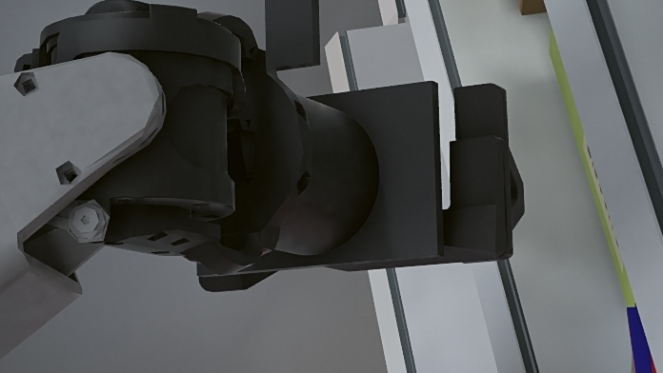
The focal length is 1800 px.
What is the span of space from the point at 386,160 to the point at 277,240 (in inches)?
2.78

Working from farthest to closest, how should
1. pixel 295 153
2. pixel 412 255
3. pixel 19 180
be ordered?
pixel 412 255 → pixel 295 153 → pixel 19 180

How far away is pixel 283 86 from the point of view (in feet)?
2.041

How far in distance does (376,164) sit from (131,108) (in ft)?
0.517

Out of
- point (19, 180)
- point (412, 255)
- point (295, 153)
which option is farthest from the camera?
point (412, 255)

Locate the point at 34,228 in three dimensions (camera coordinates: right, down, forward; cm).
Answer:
(-8.7, 1.2, 53.2)

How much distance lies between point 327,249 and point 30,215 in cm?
16.8

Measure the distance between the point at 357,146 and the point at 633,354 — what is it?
0.499 metres

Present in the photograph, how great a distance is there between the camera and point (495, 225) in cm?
66.6

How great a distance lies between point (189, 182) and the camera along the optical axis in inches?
21.65

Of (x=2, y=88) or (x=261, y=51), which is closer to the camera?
(x=2, y=88)

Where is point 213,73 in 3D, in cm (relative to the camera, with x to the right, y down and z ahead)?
(-3.7, -3.5, 56.4)

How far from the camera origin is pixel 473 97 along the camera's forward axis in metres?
0.688

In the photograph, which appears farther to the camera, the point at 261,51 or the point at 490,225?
the point at 490,225

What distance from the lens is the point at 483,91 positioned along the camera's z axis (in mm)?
686

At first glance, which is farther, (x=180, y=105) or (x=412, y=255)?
(x=412, y=255)

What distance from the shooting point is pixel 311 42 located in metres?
0.674

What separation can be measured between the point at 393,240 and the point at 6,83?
0.598 ft

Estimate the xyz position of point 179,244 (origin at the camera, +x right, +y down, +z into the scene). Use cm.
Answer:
(-4.8, 1.8, 57.5)

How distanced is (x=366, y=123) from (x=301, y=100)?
0.044m

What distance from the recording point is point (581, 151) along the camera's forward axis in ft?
4.579

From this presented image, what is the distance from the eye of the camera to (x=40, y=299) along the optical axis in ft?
1.875

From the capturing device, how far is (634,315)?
1127mm
